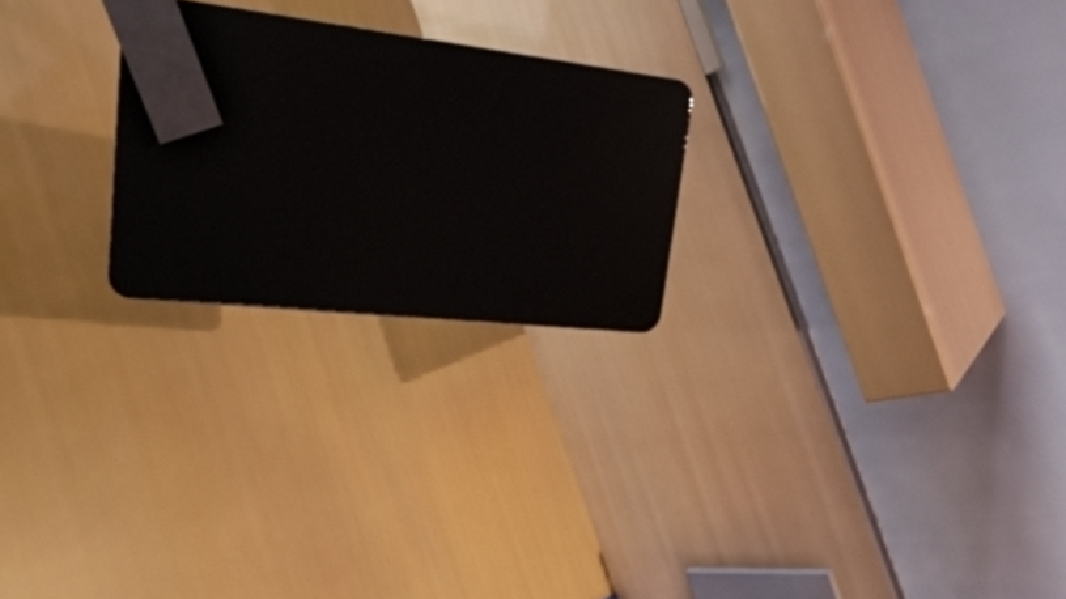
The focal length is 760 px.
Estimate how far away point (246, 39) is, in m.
0.20
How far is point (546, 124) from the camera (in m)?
0.22
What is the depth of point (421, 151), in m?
0.21
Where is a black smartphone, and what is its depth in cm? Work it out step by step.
Location: (365, 222)
Endpoints: (113, 145), (679, 183)
Span in the image = √((679 − 113)² + (183 − 145)²) = 567 px
Physical span ≈ 16.0 cm
Depth = focal length × physical span / span in the image = 760 × 16.0 / 567 = 21.4 cm
